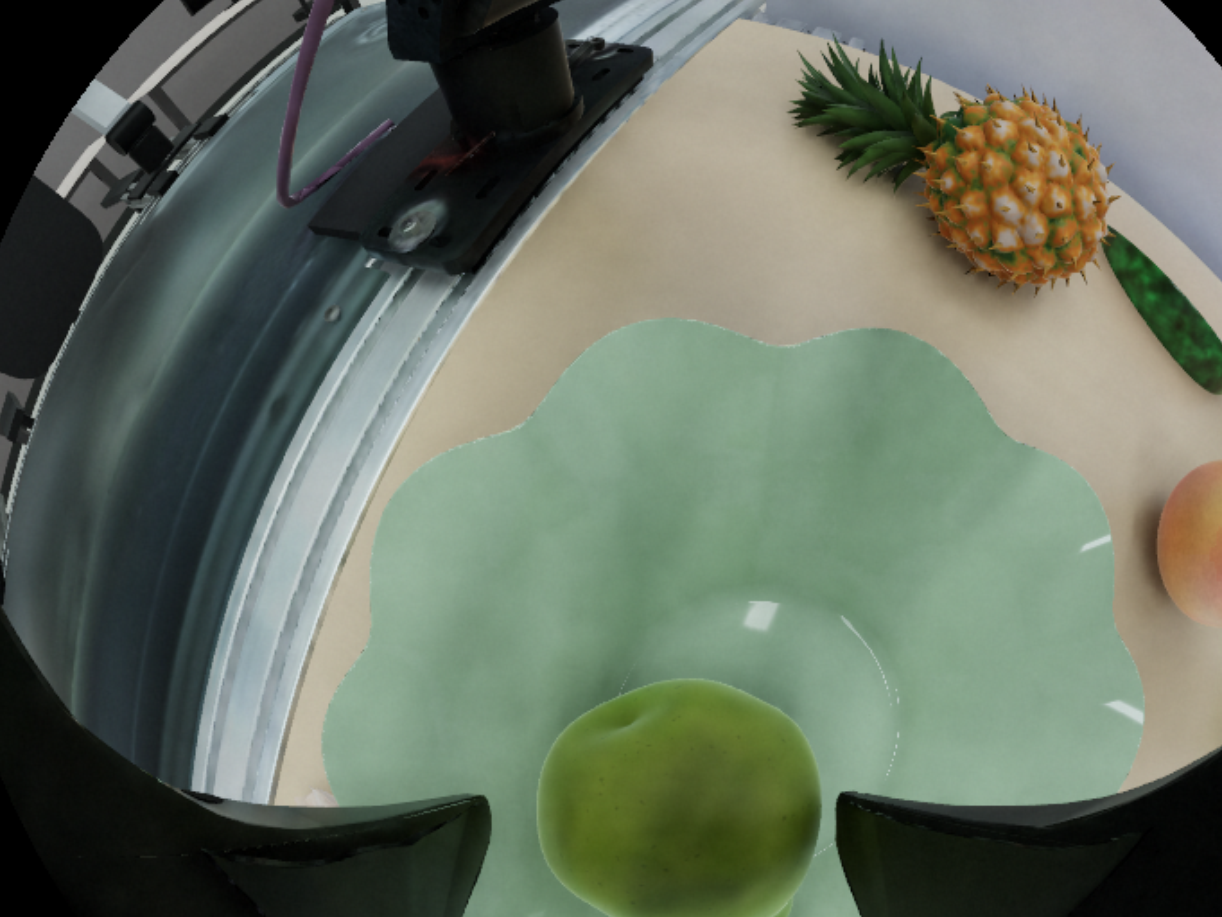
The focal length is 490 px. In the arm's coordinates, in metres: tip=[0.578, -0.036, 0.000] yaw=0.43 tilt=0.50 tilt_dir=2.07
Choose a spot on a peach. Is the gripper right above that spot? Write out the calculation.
Peach: at (1195, 530)
Where the gripper would land: (668, 736)
Error right in the image ≈ 0.220 m
Error up in the image ≈ 0.058 m
Image right, in the arm's axes = (cos(yaw), sin(yaw)) = (cos(0.43), sin(0.43)) = (0.909, 0.417)
Image up, in the arm's axes = (-sin(yaw), cos(yaw)) = (-0.417, 0.909)
Move = error right * image right + error up * image up = 0.220 * (0.909, 0.417) + 0.058 * (-0.417, 0.909) = (0.176, 0.144) m
New position = tip + move = (0.578, -0.036) + (0.176, 0.144) = (0.754, 0.108) m
Length of the move = sqrt(0.176^2 + 0.144^2) = 0.227 m
Lined up (within 0.02 m)? 0.227 >= 0.02, so no
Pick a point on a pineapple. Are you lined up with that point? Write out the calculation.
Pineapple: at (993, 176)
Where the gripper would land: (668, 736)
Error right in the image ≈ 0.127 m
Error up in the image ≈ 0.194 m
Image right, in the arm's axes = (cos(yaw), sin(yaw)) = (cos(0.43), sin(0.43)) = (0.909, 0.417)
Image up, in the arm's axes = (-sin(yaw), cos(yaw)) = (-0.417, 0.909)
Move = error right * image right + error up * image up = 0.127 * (0.909, 0.417) + 0.194 * (-0.417, 0.909) = (0.035, 0.229) m
New position = tip + move = (0.578, -0.036) + (0.035, 0.229) = (0.613, 0.193) m
Length of the move = sqrt(0.035^2 + 0.229^2) = 0.232 m
Lined up (within 0.02 m)? 0.232 >= 0.02, so no
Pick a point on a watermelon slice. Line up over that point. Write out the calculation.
Watermelon slice: at (1181, 340)
Where the gripper would land: (668, 736)
Error right in the image ≈ 0.312 m
Error up in the image ≈ 0.176 m
Image right, in the arm's axes = (cos(yaw), sin(yaw)) = (cos(0.43), sin(0.43)) = (0.909, 0.417)
Image up, in the arm's axes = (-sin(yaw), cos(yaw)) = (-0.417, 0.909)
Move = error right * image right + error up * image up = 0.312 * (0.909, 0.417) + 0.176 * (-0.417, 0.909) = (0.210, 0.290) m
New position = tip + move = (0.578, -0.036) + (0.210, 0.290) = (0.788, 0.254) m
Length of the move = sqrt(0.210^2 + 0.290^2) = 0.358 m
Lined up already (within 0.02 m)? 0.358 >= 0.02, so no
